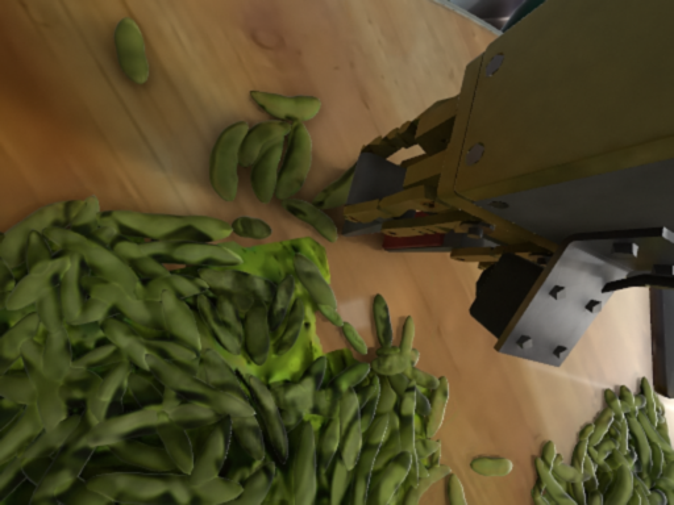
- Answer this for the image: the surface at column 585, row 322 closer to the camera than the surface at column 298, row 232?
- yes
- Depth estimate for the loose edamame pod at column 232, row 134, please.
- 172 mm
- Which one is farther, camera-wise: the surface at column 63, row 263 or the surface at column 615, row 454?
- the surface at column 615, row 454
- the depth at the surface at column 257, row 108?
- 186 mm
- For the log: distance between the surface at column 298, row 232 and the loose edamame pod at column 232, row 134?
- 66 mm
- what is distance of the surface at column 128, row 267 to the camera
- 148 mm
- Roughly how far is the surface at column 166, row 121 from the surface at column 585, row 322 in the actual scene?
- 201 mm
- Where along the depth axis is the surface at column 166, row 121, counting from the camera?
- 167 mm
